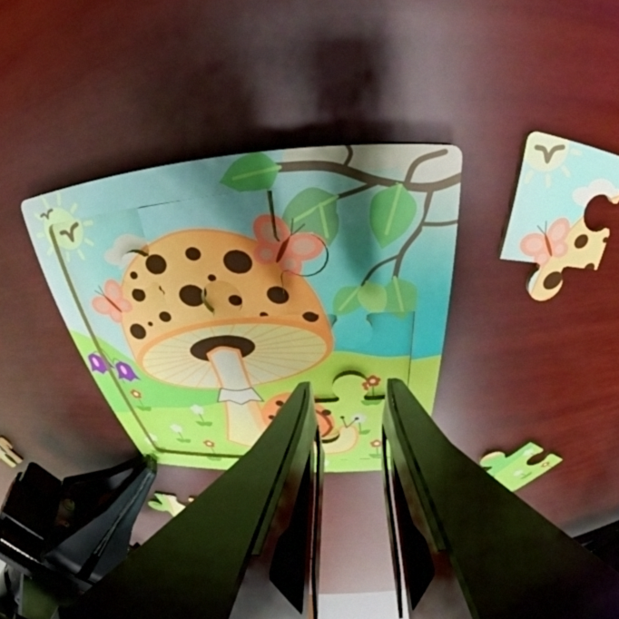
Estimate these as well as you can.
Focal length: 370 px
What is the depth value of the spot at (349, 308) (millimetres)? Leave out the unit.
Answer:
113
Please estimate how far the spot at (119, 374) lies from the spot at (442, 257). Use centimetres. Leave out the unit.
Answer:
14
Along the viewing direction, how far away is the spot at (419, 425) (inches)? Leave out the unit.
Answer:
3
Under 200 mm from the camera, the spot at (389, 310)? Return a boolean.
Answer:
True
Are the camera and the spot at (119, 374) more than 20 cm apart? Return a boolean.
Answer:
False
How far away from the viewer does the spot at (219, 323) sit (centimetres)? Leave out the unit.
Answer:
12
